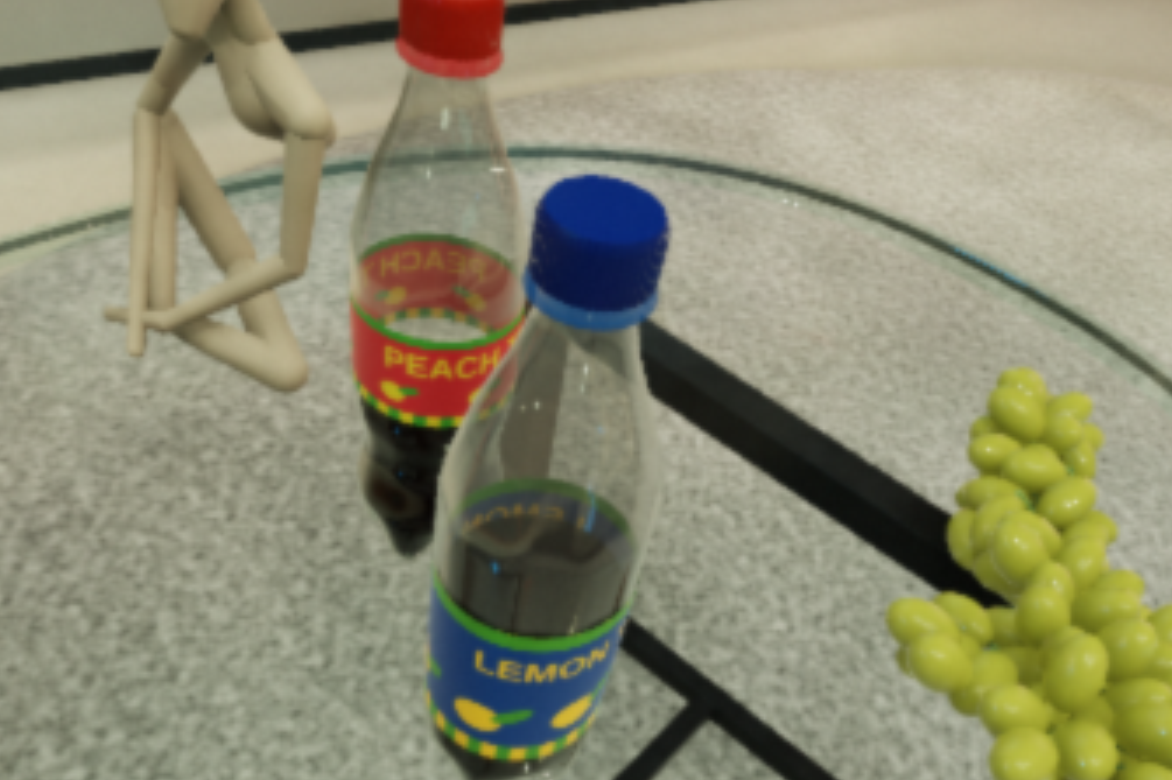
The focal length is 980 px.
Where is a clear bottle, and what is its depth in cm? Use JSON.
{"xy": [586, 484], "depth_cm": 23.7}
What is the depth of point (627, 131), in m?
1.53
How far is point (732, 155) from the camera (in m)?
1.53
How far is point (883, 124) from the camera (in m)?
1.71
